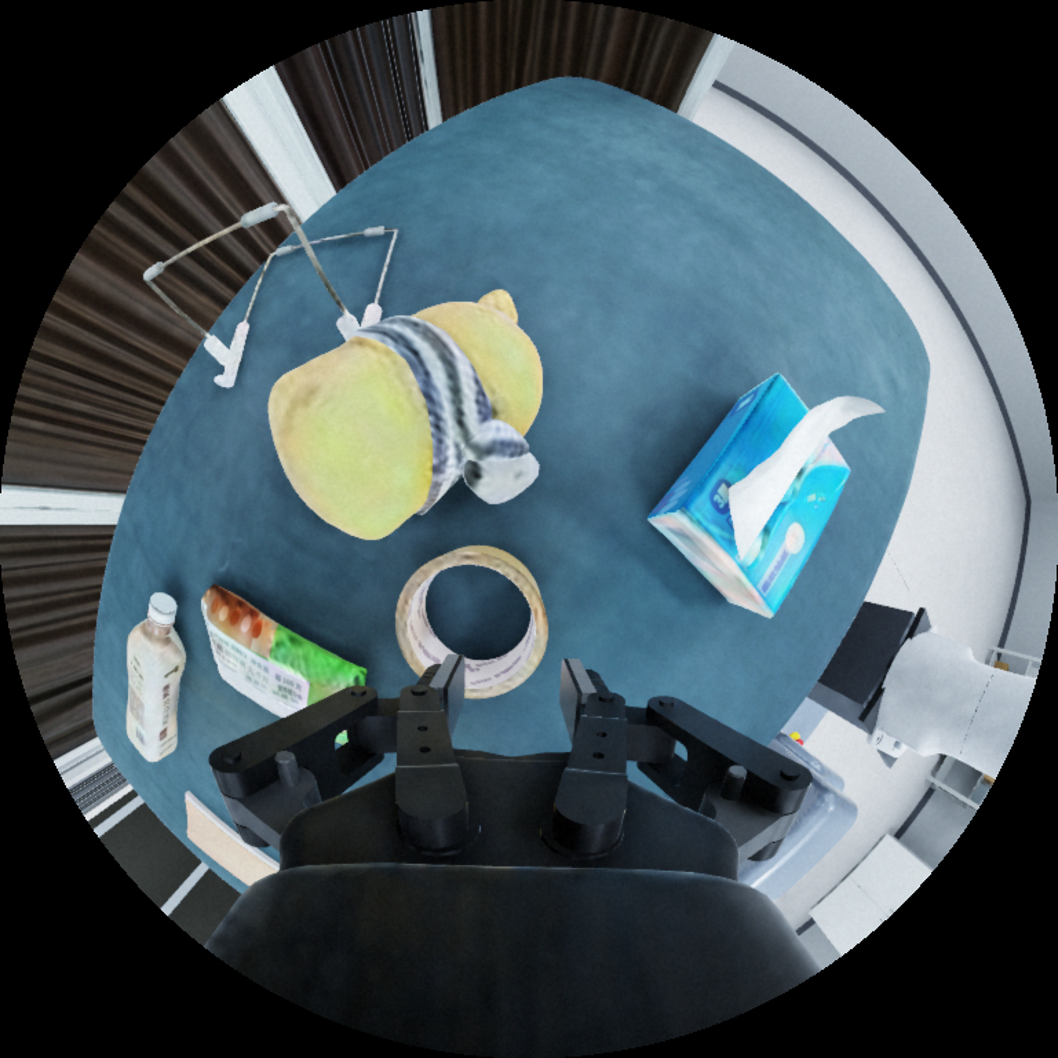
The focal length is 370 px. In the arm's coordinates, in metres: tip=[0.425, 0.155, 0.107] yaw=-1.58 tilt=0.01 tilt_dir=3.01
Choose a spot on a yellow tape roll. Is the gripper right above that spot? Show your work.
Yellow tape roll: pixel (431, 650)
Spot straight below the gripper: (514, 617)
Error right in the picture ≈ -0.054 m
Error up in the picture ≈ -0.020 m
Picture right, in the arm's axes = (cos(yaw), sin(yaw)) = (cos(-1.58), sin(-1.58)) = (-0.009, -1.000)
Picture up, in the arm's axes = (-sin(yaw), cos(yaw)) = (1.000, -0.009)
Move = error right × picture right + error up × picture up = -0.054 × (-0.009, -1.000) + (-0.020) × (1.000, -0.009) = (-0.020, 0.054) m
Target = tip + move = (0.425, 0.155) + (-0.020, 0.054) = (0.405, 0.209) m
Distance to move = √((-0.020)² + 0.054²) = 0.058 m
Lined up (within 0.02 m)? 0.058 ≥ 0.02, so no
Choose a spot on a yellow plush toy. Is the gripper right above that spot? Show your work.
Yellow plush toy: pixel (342, 430)
Spot straight below the gripper: (514, 617)
Error right in the picture ≈ -0.082 m
Error up in the picture ≈ 0.105 m
Picture right, in the arm's axes = (cos(yaw), sin(yaw)) = (cos(-1.58), sin(-1.58)) = (-0.009, -1.000)
Picture up, in the arm's axes = (-sin(yaw), cos(yaw)) = (1.000, -0.009)
Move = error right × picture right + error up × picture up = -0.082 × (-0.009, -1.000) + 0.105 × (1.000, -0.009) = (0.106, 0.081) m
Target = tip + move = (0.425, 0.155) + (0.106, 0.081) = (0.531, 0.236) m
Distance to move = √(0.106² + 0.081²) = 0.133 m
Lined up (within 0.02 m)? 0.133 ≥ 0.02, so no
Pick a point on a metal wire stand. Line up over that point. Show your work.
Metal wire stand: pixel (236, 353)
Spot straight below the gripper: (514, 617)
Error right in the picture ≈ -0.266 m
Error up in the picture ≈ 0.213 m
Picture right, in the arm's axes = (cos(yaw), sin(yaw)) = (cos(-1.58), sin(-1.58)) = (-0.009, -1.000)
Picture up, in the arm's axes = (-sin(yaw), cos(yaw)) = (1.000, -0.009)
Move = error right × picture right + error up × picture up = -0.266 × (-0.009, -1.000) + 0.213 × (1.000, -0.009) = (0.215, 0.264) m
Target = tip + move = (0.425, 0.155) + (0.215, 0.264) = (0.640, 0.419) m
Distance to move = √(0.215² + 0.264²) = 0.340 m
Lined up to begin with (within 0.02 m)? 0.340 ≥ 0.02, so no
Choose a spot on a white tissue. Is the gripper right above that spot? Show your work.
White tissue: pixel (758, 500)
Spot straight below the gripper: (514, 617)
Error right in the picture ≈ 0.120 m
Error up in the picture ≈ 0.082 m
Picture right, in the arm's axes = (cos(yaw), sin(yaw)) = (cos(-1.58), sin(-1.58)) = (-0.009, -1.000)
Picture up, in the arm's axes = (-sin(yaw), cos(yaw)) = (1.000, -0.009)
Move = error right × picture right + error up × picture up = 0.120 × (-0.009, -1.000) + 0.082 × (1.000, -0.009) = (0.081, -0.121) m
Target = tip + move = (0.425, 0.155) + (0.081, -0.121) = (0.506, 0.034) m
Distance to move = √(0.081² + (-0.121)²) = 0.146 m
Lined up (within 0.02 m)? 0.146 ≥ 0.02, so no
